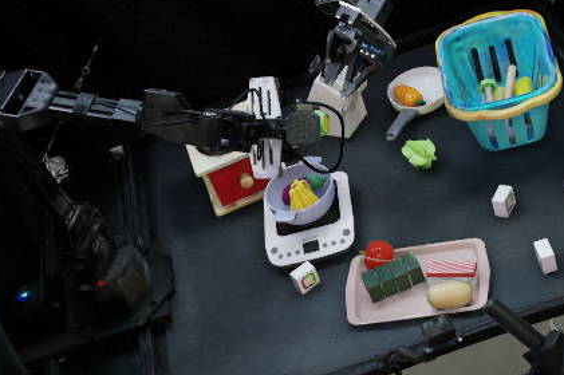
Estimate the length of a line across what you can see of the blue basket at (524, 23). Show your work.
Real size ≈ 19.2 cm
Edge pixels: (443, 94), (558, 65)
Size in pixels = √((558 − 443)² + (94 − 65)²) = 119 px
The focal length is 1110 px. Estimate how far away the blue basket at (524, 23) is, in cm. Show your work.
Depth = focal length × real size / size in pixels = 1110 × 19.2 / 119 = 179.1 cm
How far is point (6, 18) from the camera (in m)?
2.01
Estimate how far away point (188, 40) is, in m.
2.11
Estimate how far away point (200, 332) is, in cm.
181.4
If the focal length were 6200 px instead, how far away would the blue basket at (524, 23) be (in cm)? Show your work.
Depth = focal length × real size / size in pixels = 6200 × 19.2 / 119 = 1000.3 cm
